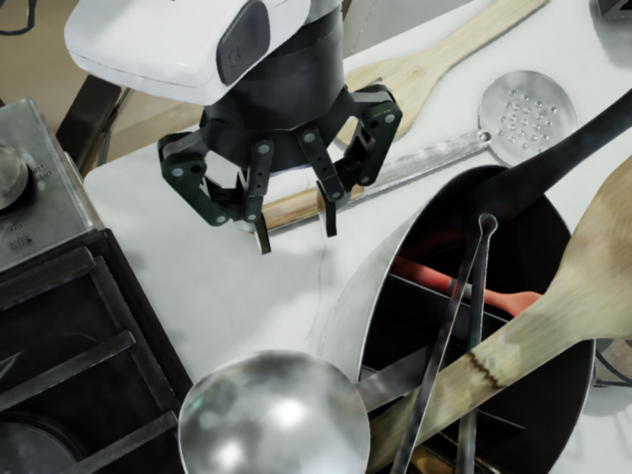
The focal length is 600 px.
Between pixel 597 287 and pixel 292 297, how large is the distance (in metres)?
0.25

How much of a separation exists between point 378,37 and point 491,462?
863 mm

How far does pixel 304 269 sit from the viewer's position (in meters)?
0.45

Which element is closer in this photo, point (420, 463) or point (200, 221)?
point (420, 463)

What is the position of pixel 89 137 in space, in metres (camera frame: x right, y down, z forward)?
(-0.478, -0.209, 1.258)

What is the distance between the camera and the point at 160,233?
438 millimetres

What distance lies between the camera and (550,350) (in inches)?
10.05

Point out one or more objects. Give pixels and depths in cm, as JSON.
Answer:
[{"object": "spoon", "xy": [525, 84], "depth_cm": 51.5}, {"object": "stove grate", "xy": [151, 368], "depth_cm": 39.9}]

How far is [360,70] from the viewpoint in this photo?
1.603 feet

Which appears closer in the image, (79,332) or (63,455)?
(63,455)

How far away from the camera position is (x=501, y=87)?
1.675 feet

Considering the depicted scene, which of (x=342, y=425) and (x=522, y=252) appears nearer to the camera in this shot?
(x=342, y=425)

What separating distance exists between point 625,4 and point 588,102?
3.67 inches

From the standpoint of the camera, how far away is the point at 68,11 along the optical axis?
141.3 centimetres

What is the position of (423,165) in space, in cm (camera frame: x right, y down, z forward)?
(8.6, -5.7, 47.9)

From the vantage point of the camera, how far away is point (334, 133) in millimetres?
338

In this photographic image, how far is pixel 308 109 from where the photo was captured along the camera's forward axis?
0.944ft

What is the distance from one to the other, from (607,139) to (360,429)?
194 millimetres
